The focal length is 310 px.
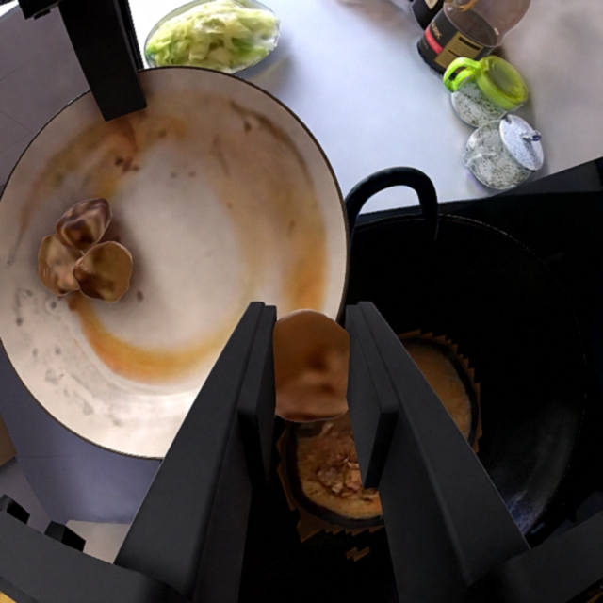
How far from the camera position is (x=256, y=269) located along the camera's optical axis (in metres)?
0.15

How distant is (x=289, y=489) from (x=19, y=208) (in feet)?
1.00

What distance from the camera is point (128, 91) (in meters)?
0.10

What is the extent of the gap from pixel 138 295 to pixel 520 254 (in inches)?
10.63

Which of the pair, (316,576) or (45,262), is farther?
(316,576)

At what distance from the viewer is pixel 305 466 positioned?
265 millimetres

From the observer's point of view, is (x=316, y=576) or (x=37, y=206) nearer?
(x=37, y=206)

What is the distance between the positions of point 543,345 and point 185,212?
32.9 centimetres

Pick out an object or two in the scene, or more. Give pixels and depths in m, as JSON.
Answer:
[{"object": "glass jar", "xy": [485, 160], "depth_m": 0.319}, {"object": "green lidded jar", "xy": [471, 88], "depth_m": 0.301}]

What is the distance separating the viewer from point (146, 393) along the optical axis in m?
0.14

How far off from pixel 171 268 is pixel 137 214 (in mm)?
36

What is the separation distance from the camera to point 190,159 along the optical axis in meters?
0.14

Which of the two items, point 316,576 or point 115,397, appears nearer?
point 115,397

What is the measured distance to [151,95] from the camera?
118 mm

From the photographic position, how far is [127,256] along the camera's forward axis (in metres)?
0.12

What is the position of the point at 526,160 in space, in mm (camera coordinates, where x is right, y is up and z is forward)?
(281, 176, 280)

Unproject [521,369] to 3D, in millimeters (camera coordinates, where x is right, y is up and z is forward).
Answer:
(231, -72, 258)

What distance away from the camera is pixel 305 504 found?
0.26 meters
